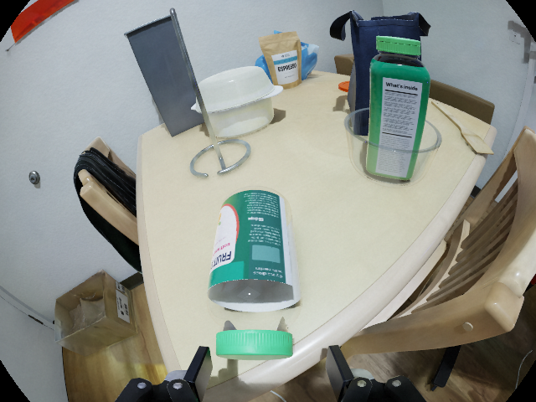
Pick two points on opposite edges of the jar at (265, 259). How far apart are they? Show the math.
Real size ≈ 7.1 cm
Edge pixels: (212, 259), (297, 259)
Size in the image = 297 - 212 = 85 px
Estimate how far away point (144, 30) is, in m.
0.37
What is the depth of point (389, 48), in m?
0.17
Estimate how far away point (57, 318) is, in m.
0.72
